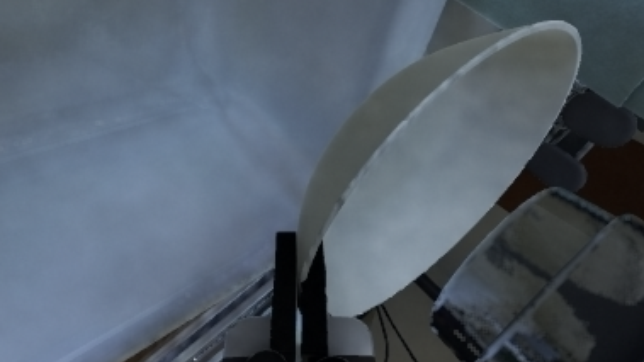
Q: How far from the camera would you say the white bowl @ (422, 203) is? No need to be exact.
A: ~19 cm
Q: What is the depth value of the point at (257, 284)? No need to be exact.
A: ~55 cm
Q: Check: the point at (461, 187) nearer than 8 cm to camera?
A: No
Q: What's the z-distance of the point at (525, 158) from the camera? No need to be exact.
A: ~18 cm
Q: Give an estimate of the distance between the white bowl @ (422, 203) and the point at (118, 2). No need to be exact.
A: ~28 cm
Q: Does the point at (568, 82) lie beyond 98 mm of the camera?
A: Yes
